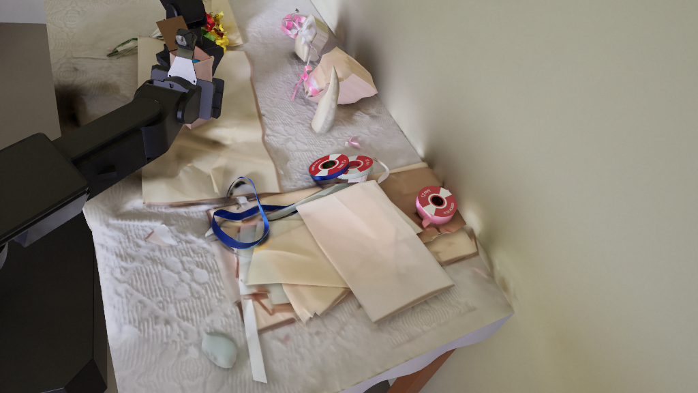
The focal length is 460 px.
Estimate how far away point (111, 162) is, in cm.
59.1
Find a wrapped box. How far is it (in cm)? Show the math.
Position in the image: (312, 43)
Opposite edges: (294, 46), (327, 29)
Span in the image = sqrt((327 - 294)**2 + (46 - 29)**2) = 37 px
True span ~ 11.5 cm
Distance from the camera = focal length * true span / span in the image = 460 * 11.5 / 37 = 143.0 cm
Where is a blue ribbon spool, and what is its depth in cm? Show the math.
Position in the image: (338, 162)
Opposite edges: (310, 173), (348, 160)
Span in the image = sqrt((348 - 310)**2 + (173 - 160)**2) = 40 px
True span ~ 9.2 cm
Distance from the camera = focal length * true span / span in the image = 460 * 9.2 / 40 = 105.8 cm
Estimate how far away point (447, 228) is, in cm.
101.3
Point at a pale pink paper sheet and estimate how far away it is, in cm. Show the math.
Position in the image: (358, 246)
Opposite edges: (341, 189), (412, 306)
Span in the image = sqrt((412 - 341)**2 + (306 - 189)**2) = 137 px
True span ~ 28.8 cm
Distance from the camera = focal length * true span / span in the image = 460 * 28.8 / 137 = 96.7 cm
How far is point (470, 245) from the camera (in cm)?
101.7
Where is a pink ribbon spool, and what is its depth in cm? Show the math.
Position in the image: (444, 215)
Opposite edges: (427, 186), (444, 223)
Span in the image = sqrt((444 - 427)**2 + (223 - 186)**2) = 41 px
True span ~ 9.5 cm
Distance from the camera = focal length * true span / span in the image = 460 * 9.5 / 41 = 106.6 cm
